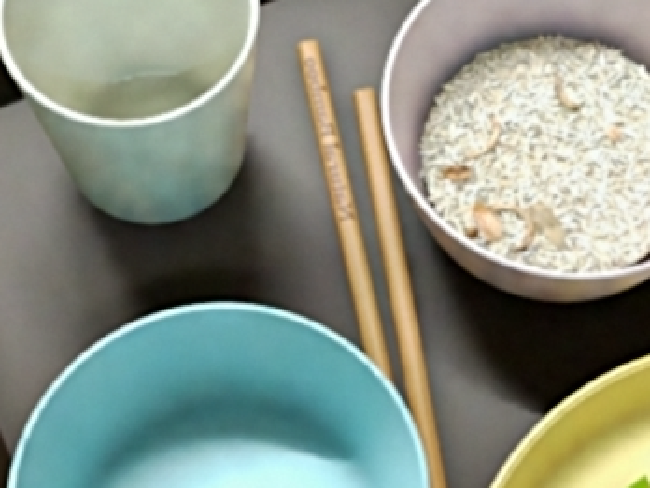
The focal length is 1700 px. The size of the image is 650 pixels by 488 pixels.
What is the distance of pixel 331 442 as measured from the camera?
1.728 ft

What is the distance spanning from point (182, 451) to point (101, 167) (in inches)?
3.58

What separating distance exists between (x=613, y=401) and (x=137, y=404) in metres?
0.15

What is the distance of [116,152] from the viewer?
50.1cm

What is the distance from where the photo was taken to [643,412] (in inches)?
20.81

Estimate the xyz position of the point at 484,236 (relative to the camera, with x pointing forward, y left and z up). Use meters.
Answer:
(0.543, -0.051, 0.002)

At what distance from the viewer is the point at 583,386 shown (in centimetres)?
54.0

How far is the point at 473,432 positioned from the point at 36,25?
0.18 meters

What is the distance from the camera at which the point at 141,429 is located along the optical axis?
528 millimetres

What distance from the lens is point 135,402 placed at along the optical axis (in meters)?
0.52

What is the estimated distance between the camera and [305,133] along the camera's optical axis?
1.901ft

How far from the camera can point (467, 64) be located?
579 millimetres

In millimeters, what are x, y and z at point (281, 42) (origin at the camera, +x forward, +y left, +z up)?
(595, 15, 70)

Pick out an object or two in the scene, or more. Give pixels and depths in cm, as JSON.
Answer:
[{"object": "blue bowl", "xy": [178, 473], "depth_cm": 52.5}, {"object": "rice", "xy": [579, 189], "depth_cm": 55.1}]

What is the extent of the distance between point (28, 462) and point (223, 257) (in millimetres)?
108
